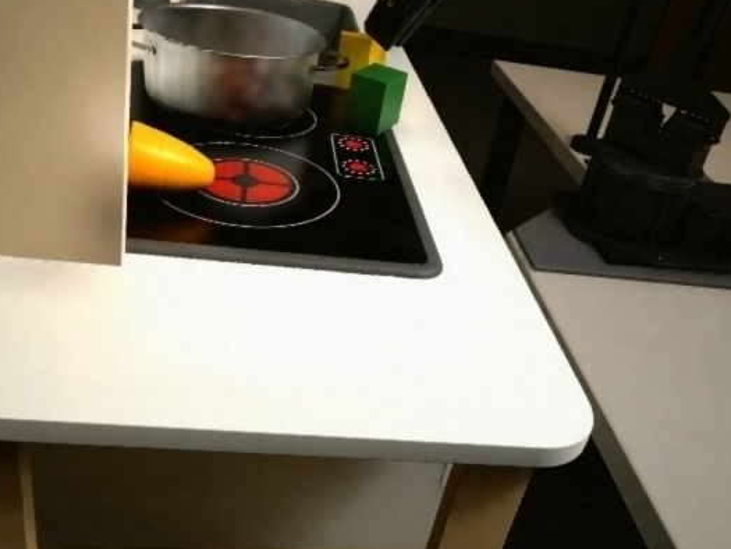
Which is the closer of the two, the silver pot near (270, 87) or pixel (213, 205)?
Pixel (213, 205), it seems.
How far does the carrot near (177, 174) lie from the point of view of this shot?
37.8 centimetres.
Please give distance of the carrot near (177, 174) from the silver pot near (270, 87).
approx 11.7 centimetres
Judge whether the green block near (372, 98) lies more than 70 centimetres away from the camera. (Y/N)
N.
From this vantage point, how far off is pixel (703, 279)?
It's 70.0 centimetres away.
How far would I have to move to get from pixel (301, 226) to the green block near (372, 98) in a straight line?
Straight line: 15.6 centimetres.
